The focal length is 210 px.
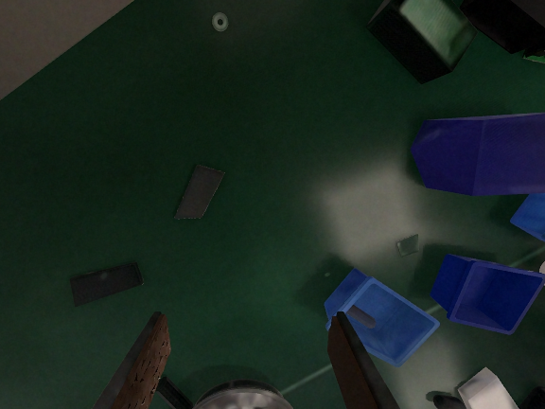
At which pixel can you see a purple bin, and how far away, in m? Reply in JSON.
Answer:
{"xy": [446, 151], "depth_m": 0.281}

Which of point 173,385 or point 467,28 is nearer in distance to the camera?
point 467,28

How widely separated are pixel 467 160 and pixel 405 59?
0.140 meters

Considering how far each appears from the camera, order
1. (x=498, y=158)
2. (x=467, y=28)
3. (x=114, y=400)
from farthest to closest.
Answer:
(x=498, y=158) → (x=467, y=28) → (x=114, y=400)

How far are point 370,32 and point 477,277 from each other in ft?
1.324

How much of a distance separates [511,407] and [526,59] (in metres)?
0.593

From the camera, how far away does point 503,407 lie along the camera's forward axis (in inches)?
17.25

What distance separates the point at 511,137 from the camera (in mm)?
264

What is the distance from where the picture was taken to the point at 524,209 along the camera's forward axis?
0.355 m

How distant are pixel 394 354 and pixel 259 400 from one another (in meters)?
0.236

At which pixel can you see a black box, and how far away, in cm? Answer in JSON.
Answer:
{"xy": [400, 24], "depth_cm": 23.7}

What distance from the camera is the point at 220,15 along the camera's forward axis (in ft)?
0.758

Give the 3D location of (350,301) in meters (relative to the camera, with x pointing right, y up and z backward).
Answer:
(0.096, -0.129, -0.290)

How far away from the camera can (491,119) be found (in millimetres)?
256

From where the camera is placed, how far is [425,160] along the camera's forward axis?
11.73 inches

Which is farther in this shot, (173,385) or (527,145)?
(173,385)

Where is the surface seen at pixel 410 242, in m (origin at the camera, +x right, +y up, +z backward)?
(0.200, -0.059, -0.342)

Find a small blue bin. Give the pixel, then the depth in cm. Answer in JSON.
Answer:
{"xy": [474, 290], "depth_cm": 38.3}

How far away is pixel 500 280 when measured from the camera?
376mm

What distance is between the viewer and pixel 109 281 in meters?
0.268
